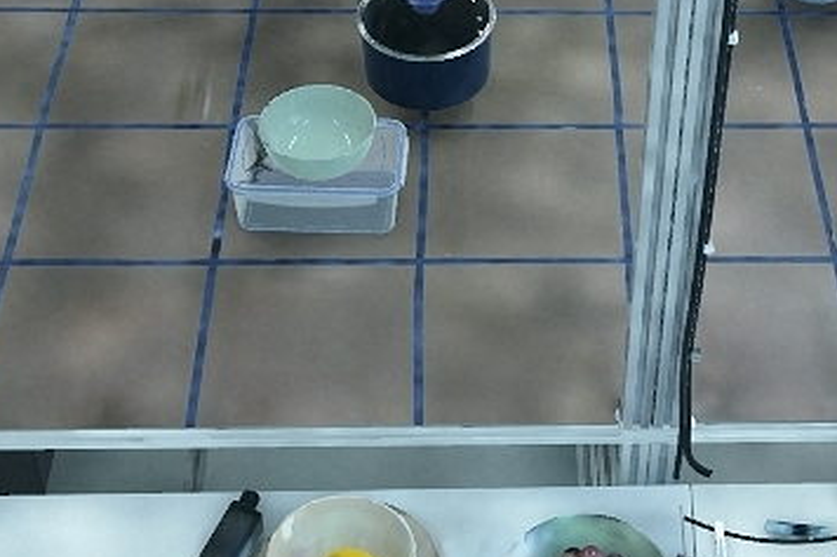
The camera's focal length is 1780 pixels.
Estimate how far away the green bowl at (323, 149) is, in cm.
204.5
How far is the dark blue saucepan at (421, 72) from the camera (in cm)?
220.7
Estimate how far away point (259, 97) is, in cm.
227.9
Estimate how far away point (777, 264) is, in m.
2.082
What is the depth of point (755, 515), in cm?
190.4
